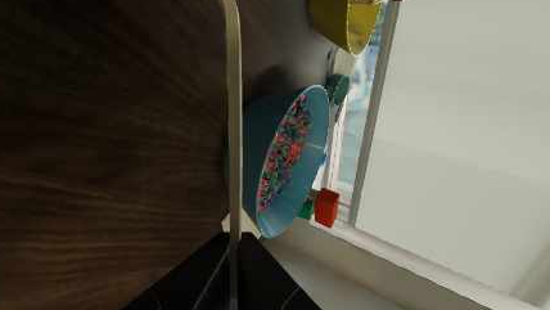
Aligning with the yellow bowl at (323, 17). Lateral correction? Vertical correction, in millimeters? Don't use digits.
=> Ninety-four millimetres to the right, then ninety millimetres up
Suppose you drive the end effector forward by 100 millimetres. Would you still come up short of the red block at (325, 211)? Return a boolean.
=> True
How far must you still advance to be level with the yellow bowl at (323, 17), in millimeters? Don't use digits.
=> Three hundred four millimetres
Would a move to the left bring the gripper in line with the red block at (325, 211)? Return a boolean.
=> False
